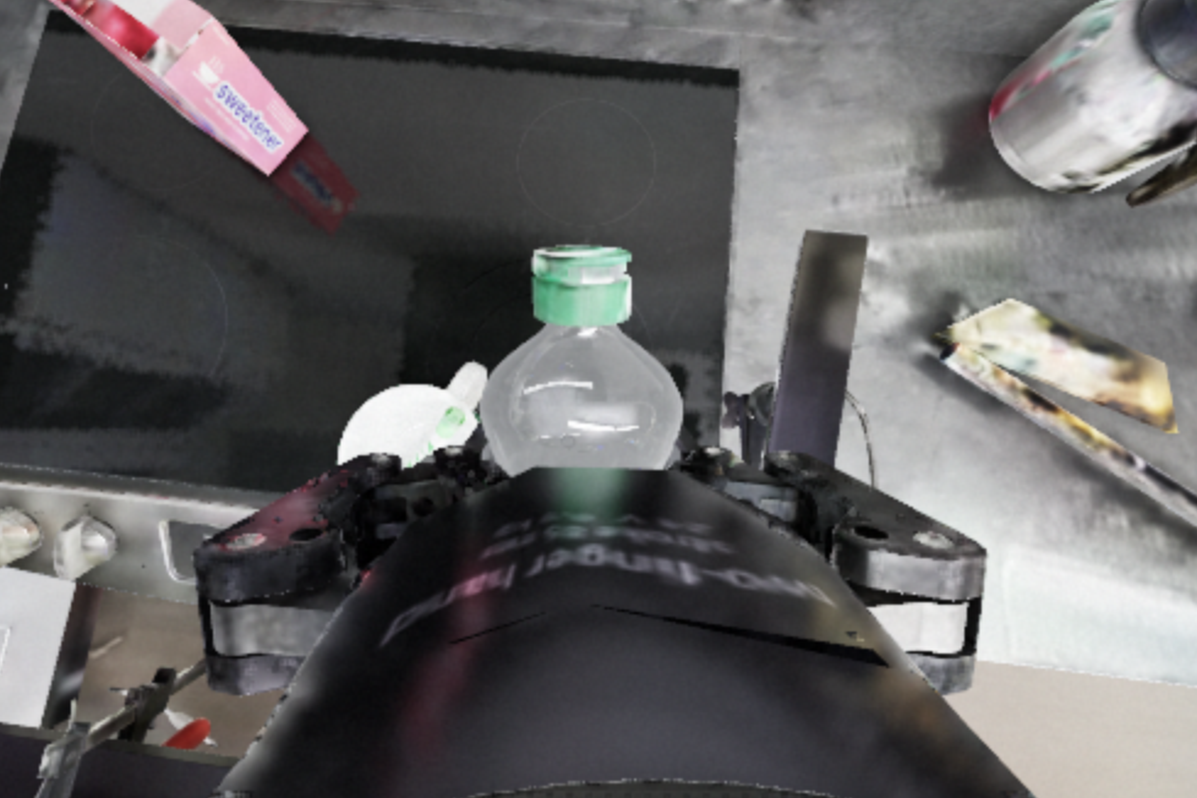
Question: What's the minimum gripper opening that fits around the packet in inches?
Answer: approximately 2.6 inches

